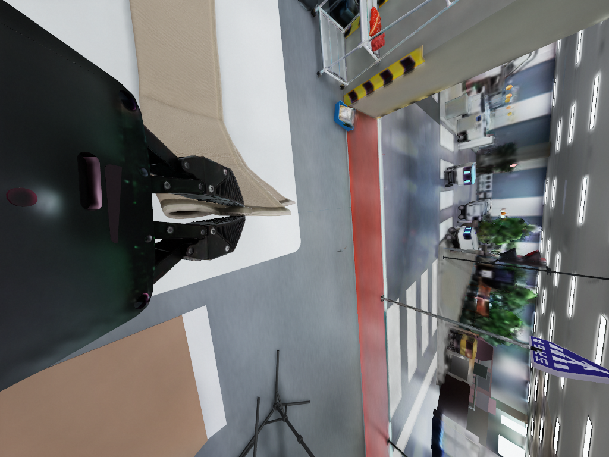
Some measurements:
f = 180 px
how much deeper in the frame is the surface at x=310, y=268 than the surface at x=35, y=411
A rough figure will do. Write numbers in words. one hundred seven centimetres
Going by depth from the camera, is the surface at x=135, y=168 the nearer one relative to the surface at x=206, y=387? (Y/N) Y
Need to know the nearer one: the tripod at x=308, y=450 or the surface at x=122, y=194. the surface at x=122, y=194
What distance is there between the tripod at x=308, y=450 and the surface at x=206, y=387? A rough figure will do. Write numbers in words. eighty-four centimetres
